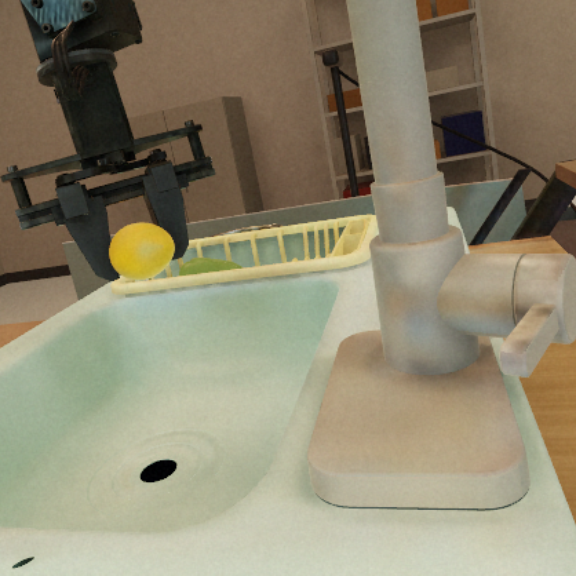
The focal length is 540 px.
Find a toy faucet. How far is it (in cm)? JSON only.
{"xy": [444, 452], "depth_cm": 12.7}
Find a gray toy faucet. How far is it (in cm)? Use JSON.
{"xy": [463, 299], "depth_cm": 15.3}
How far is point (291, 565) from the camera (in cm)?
11.5
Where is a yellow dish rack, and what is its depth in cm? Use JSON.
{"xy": [352, 244], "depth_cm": 38.7}
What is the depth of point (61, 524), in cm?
23.2
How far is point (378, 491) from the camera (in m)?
0.125
